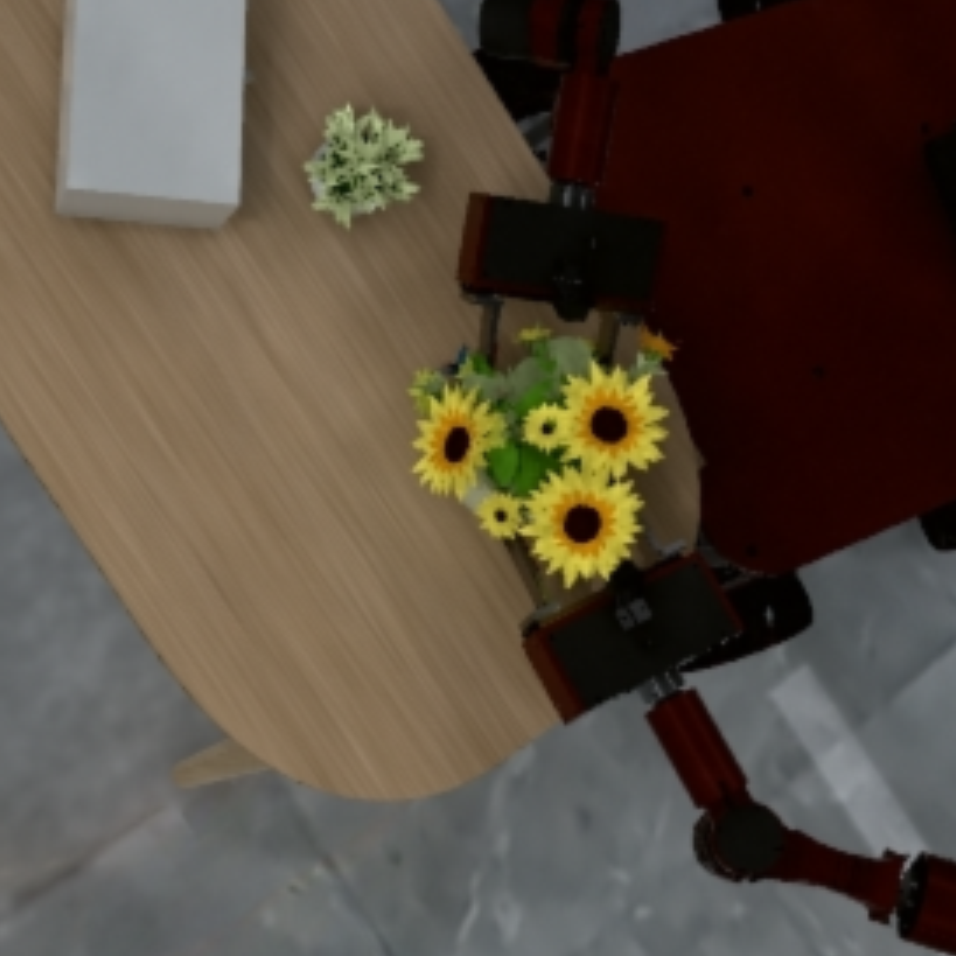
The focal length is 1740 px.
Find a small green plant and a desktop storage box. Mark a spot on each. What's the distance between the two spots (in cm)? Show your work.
Small green plant: at (348, 190), depth ≈ 144.0 cm
Desktop storage box: at (162, 15), depth ≈ 137.9 cm
Offset across the image ≈ 19.6 cm
Depth offset = 144.0 − 137.9 = 6.1 cm
Distance = √(offset across the image² + depth offset²) = √(19.6² + 6.1²) = 20.5 cm
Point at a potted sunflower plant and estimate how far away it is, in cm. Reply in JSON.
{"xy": [555, 470], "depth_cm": 138.9}
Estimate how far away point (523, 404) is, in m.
1.38
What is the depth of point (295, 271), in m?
1.47
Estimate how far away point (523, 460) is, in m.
1.37
